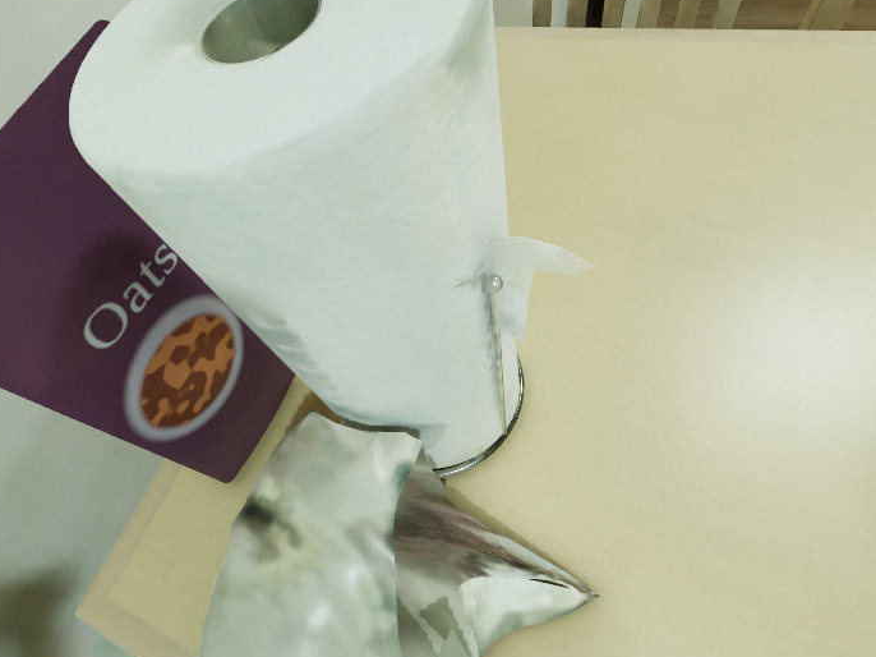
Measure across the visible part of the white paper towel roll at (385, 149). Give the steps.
Physical span: about 12.2 cm
Opposite edges: (228, 305), (495, 41)
Apparent span = sqrt((495 - 228)^2 + (305 - 41)^2) = 375 px
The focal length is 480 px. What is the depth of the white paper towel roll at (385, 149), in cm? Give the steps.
Depth = focal length * physical span / apparent span = 480 * 12.2 / 375 = 15.6 cm
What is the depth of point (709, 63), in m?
0.481
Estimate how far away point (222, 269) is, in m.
0.161
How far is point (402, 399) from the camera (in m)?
0.249
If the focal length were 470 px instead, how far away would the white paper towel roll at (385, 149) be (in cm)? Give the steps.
Depth = focal length * physical span / apparent span = 470 * 12.2 / 375 = 15.3 cm
